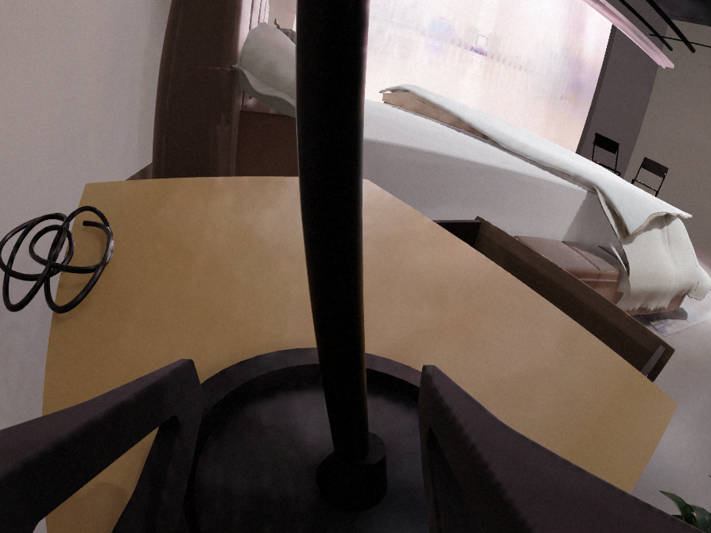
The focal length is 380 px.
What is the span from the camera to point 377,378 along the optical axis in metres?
0.183

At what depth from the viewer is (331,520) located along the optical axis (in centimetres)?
11.2

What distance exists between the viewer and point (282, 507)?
4.46 inches

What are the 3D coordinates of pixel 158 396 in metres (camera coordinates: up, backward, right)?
(-0.026, -0.067, -0.040)

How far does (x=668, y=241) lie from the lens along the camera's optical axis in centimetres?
121.1

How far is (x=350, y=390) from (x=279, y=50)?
90.1 cm

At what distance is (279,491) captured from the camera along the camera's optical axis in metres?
0.119

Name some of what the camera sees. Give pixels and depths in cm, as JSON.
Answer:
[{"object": "white blanket", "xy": [647, 285], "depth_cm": 104.3}]

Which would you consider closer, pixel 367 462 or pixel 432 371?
pixel 432 371

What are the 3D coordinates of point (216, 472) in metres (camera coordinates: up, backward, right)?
(-0.077, -0.121, -0.053)

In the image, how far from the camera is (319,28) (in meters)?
0.048

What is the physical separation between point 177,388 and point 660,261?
155.6 cm

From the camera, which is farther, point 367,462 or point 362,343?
point 367,462

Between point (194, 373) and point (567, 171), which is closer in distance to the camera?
point (194, 373)

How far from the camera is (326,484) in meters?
0.119

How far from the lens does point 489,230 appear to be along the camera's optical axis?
697 millimetres

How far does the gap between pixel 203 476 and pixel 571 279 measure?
61.3cm

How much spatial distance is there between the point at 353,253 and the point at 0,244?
29.4 centimetres
